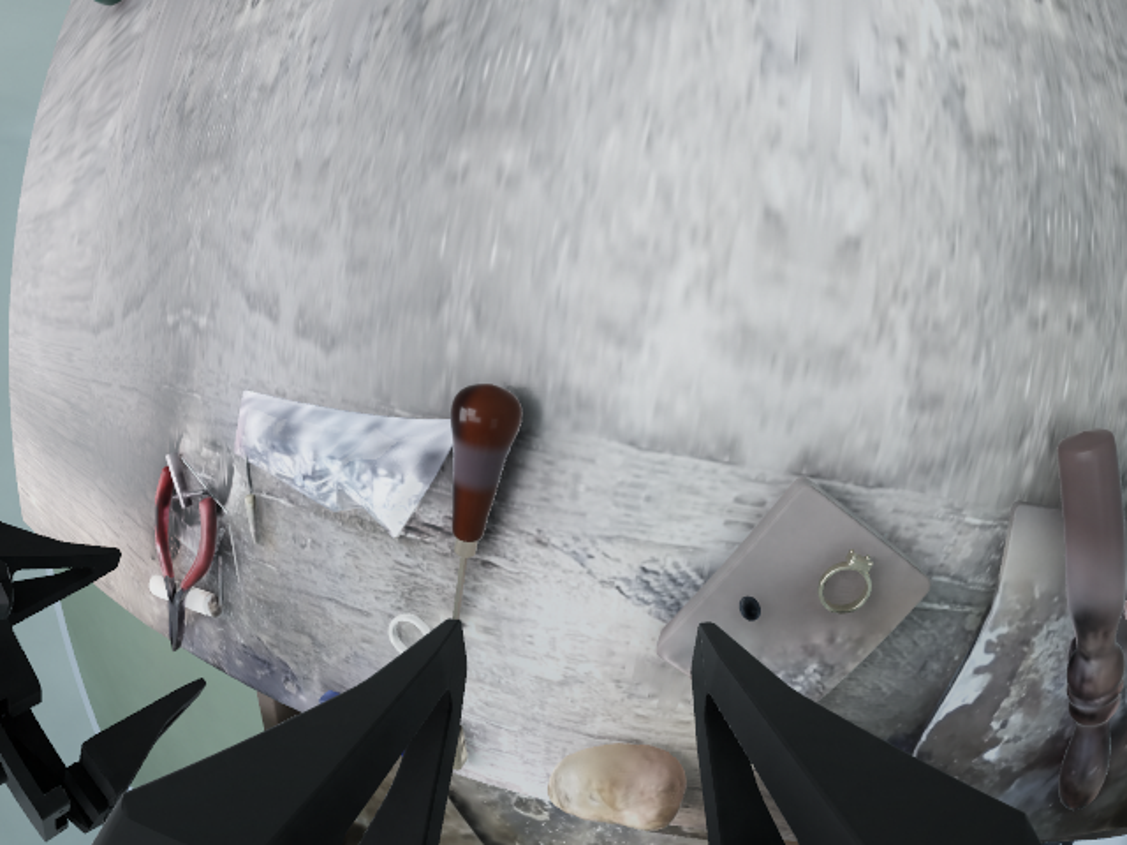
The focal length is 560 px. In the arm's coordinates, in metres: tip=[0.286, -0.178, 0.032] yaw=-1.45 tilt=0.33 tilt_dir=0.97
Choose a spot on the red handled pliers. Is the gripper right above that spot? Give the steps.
Red handled pliers: at (210, 536)
Going straight down, the gripper lands at: (645, 520)
Gap right in the picture ≈ -0.218 m
Gap up in the picture ≈ -0.033 m
Picture right, in the arm's axes = (cos(yaw), sin(yaw)) = (cos(-1.45), sin(-1.45)) = (0.121, -0.993)
Picture up, in the arm's axes = (-sin(yaw), cos(yaw)) = (0.993, 0.121)
Move = gap right × picture right + gap up × picture up = -0.218 × (0.121, -0.993) + (-0.033) × (0.993, 0.121) = (-0.059, 0.212) m
Target = tip + move = (0.286, -0.178) + (-0.059, 0.212) = (0.227, 0.034) m
Length of the move = √((-0.059)² + 0.212²) = 0.220 m
Lined up (within 0.02 m)? 0.220 ≥ 0.02, so no
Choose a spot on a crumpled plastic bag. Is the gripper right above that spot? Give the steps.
Crumpled plastic bag: at (411, 453)
Going straight down, the gripper lands at: (645, 520)
Gap right in the picture ≈ -0.088 m
Gap up in the picture ≈ 0.019 m
Picture right, in the arm's axes = (cos(yaw), sin(yaw)) = (cos(-1.45), sin(-1.45)) = (0.121, -0.993)
Picture up, in the arm's axes = (-sin(yaw), cos(yaw)) = (0.993, 0.121)
Move = gap right × picture right + gap up × picture up = -0.088 × (0.121, -0.993) + 0.019 × (0.993, 0.121) = (0.008, 0.090) m
Target = tip + move = (0.286, -0.178) + (0.008, 0.090) = (0.294, -0.088) m
Length of the move = √(0.008² + 0.090²) = 0.090 m
Lined up (within 0.02 m)? 0.090 ≥ 0.02, so no
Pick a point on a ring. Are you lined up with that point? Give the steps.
Ring: at (860, 562)
Going straight down, the gripper lands at: (645, 520)
Gap right in the picture ≈ 0.070 m
Gap up in the picture ≈ -0.003 m
Picture right, in the arm's axes = (cos(yaw), sin(yaw)) = (cos(-1.45), sin(-1.45)) = (0.121, -0.993)
Picture up, in the arm's axes = (-sin(yaw), cos(yaw)) = (0.993, 0.121)
Move = gap right × picture right + gap up × picture up = 0.070 × (0.121, -0.993) + (-0.003) × (0.993, 0.121) = (0.005, -0.070) m
Target = tip + move = (0.286, -0.178) + (0.005, -0.070) = (0.291, -0.248) m
Length of the move = √(0.005² + (-0.070)²) = 0.070 m
Lined up (within 0.02 m)? 0.070 ≥ 0.02, so no
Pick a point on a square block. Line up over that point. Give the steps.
Square block: at (821, 662)
Going straight down, the gripper lands at: (645, 520)
Gap right in the picture ≈ 0.065 m
Gap up in the picture ≈ -0.043 m
Picture right, in the arm's axes = (cos(yaw), sin(yaw)) = (cos(-1.45), sin(-1.45)) = (0.121, -0.993)
Picture up, in the arm's axes = (-sin(yaw), cos(yaw)) = (0.993, 0.121)
Move = gap right × picture right + gap up × picture up = 0.065 × (0.121, -0.993) + (-0.043) × (0.993, 0.121) = (-0.035, -0.070) m
Target = tip + move = (0.286, -0.178) + (-0.035, -0.070) = (0.251, -0.248) m
Length of the move = √((-0.035)² + (-0.070)²) = 0.078 m
Lined up before moving (within 0.02 m)? 0.078 ≥ 0.02, so no
